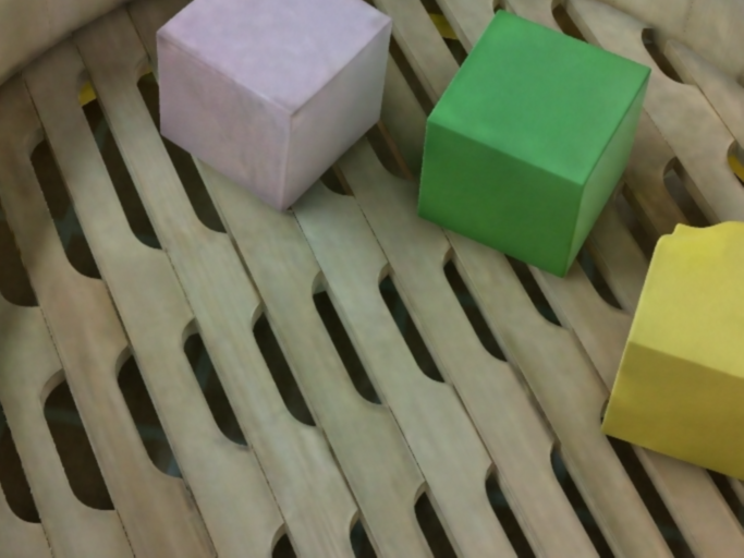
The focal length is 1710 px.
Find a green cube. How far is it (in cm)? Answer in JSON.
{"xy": [558, 113], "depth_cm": 33.6}
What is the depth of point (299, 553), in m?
0.318
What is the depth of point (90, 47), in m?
0.388
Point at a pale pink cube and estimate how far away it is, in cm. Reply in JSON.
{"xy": [233, 58], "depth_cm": 34.1}
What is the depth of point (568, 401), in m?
0.338
